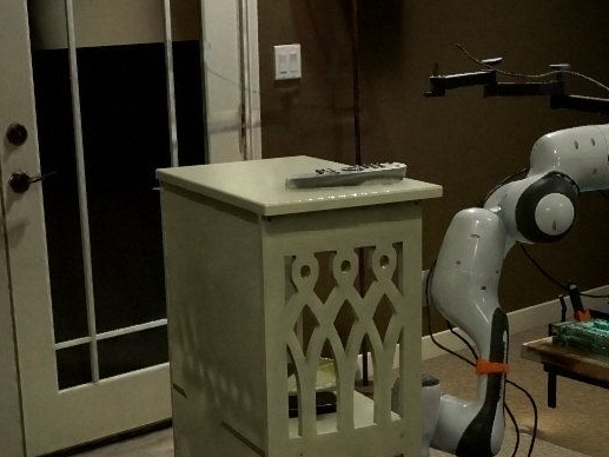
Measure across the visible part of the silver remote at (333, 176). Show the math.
Actual size ≈ 16.0 cm
Endpoints: (285, 180), (405, 172)
Size in pixels = √((405 − 285)² + (180 − 172)²) = 120 px
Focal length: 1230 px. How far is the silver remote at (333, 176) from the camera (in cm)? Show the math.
Depth = focal length × actual size / size in pixels = 1230 × 16.0 / 120 = 164.0 cm
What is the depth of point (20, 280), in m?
3.650
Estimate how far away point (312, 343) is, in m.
1.618
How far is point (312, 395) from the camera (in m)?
1.634
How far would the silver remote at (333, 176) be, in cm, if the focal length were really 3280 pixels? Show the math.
Depth = focal length × actual size / size in pixels = 3280 × 16.0 / 120 = 437.3 cm
